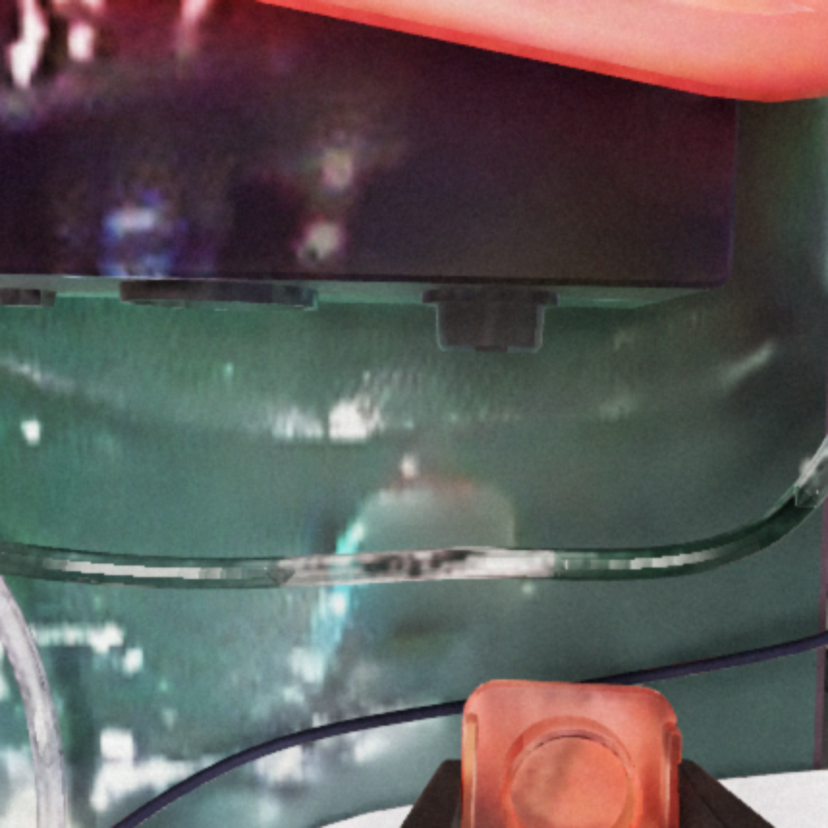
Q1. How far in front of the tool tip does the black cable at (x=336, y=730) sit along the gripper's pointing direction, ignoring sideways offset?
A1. Projected onto the approach axis, the distance from the fingertips to the black cable at (x=336, y=730) comes to 1.8 inches.

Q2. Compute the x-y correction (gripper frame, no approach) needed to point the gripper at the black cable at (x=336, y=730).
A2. To center the black cable at (x=336, y=730) on the tool axis, the gripper moves 1.9 inches left and 0.9 inches down.

